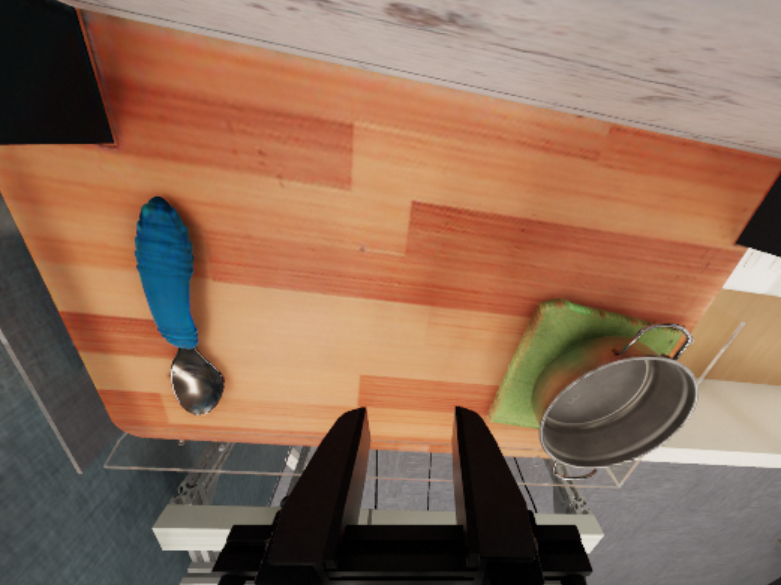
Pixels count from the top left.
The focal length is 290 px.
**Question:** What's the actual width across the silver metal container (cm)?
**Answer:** Around 9.8 centimetres

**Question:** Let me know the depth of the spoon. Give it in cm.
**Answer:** Around 14.8 centimetres

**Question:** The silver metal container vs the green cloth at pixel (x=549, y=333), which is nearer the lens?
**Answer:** The green cloth

